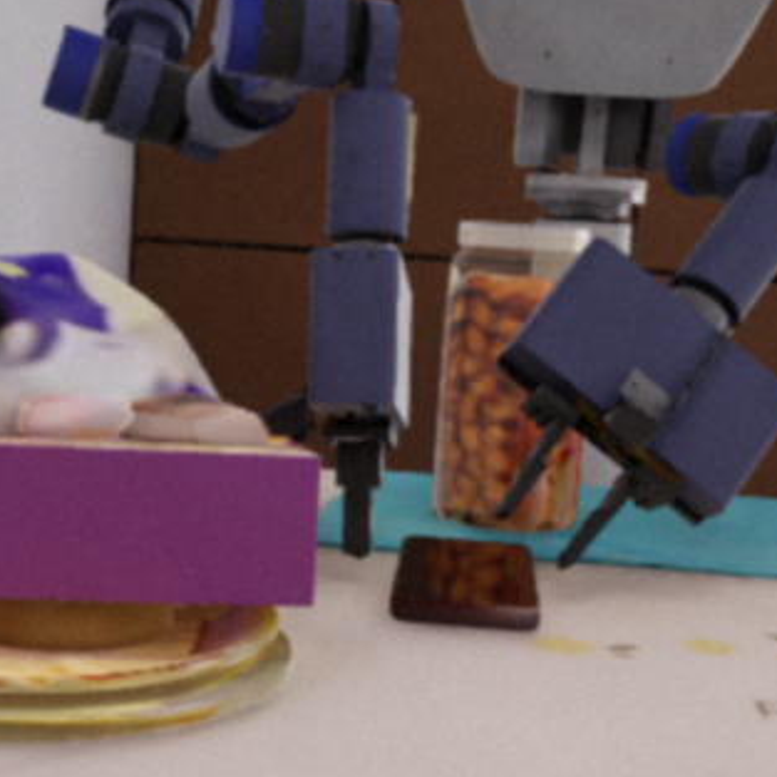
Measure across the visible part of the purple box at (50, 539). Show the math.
Physical size ≈ 6.8 cm
Endpoints: (49, 600), (53, 439)
Apparent size = √((53 − 49)² + (600 − 439)²) = 161 px
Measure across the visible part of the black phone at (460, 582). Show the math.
Physical size ≈ 7.7 cm
Endpoints: (395, 577), (538, 588)
Apparent size = √((538 − 395)² + (588 − 577)²) = 143 px
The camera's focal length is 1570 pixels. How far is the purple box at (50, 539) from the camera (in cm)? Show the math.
Depth = focal length × physical size ÷ apparent size = 1570 × 6.8 ÷ 161 = 66.3 cm
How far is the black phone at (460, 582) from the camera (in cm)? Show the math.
Depth = focal length × physical size ÷ apparent size = 1570 × 7.7 ÷ 143 = 84.5 cm
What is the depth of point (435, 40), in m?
2.47
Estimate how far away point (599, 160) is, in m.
1.60
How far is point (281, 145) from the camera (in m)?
2.51
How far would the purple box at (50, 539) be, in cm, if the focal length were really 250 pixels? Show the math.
Depth = focal length × physical size ÷ apparent size = 250 × 6.8 ÷ 161 = 10.6 cm
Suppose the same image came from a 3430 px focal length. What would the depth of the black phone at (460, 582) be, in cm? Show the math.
Depth = focal length × physical size ÷ apparent size = 3430 × 7.7 ÷ 143 = 184.7 cm
